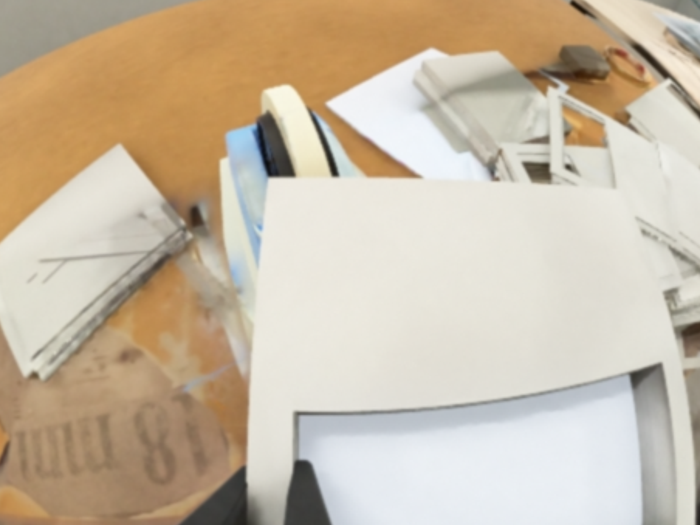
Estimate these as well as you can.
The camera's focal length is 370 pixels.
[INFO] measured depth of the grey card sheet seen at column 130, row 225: 23 centimeters
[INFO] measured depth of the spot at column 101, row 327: 21 centimeters
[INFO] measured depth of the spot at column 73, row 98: 31 centimeters
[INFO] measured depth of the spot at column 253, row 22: 38 centimeters
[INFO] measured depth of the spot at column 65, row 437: 17 centimeters
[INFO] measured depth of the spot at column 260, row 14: 39 centimeters
